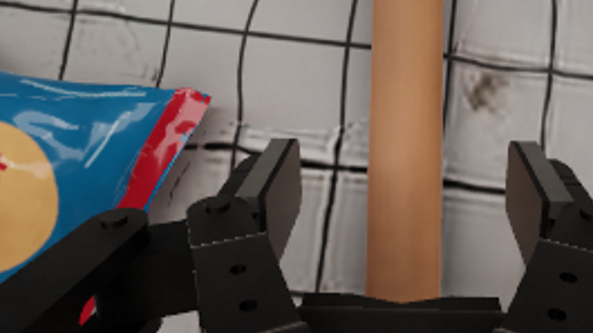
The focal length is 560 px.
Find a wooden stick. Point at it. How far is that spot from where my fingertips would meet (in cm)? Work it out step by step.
Where the fingertips would meet: at (403, 175), depth: about 15.4 cm
Wooden stick: at (394, 202), depth: about 18.5 cm
Forward = object depth - fingertip depth = 18.5 - 15.4 = 3.1 cm
Right of the fingertips: about -0.1 cm
Down from the fingertips: about 1.4 cm
Straight-line distance = sqrt(forward^2 + right^2 + down^2) = sqrt(3.1^2 + (-0.1)^2 + 1.4^2) = 3.4 cm
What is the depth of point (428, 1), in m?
0.196
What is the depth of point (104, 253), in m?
0.097
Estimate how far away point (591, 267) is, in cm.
8.4
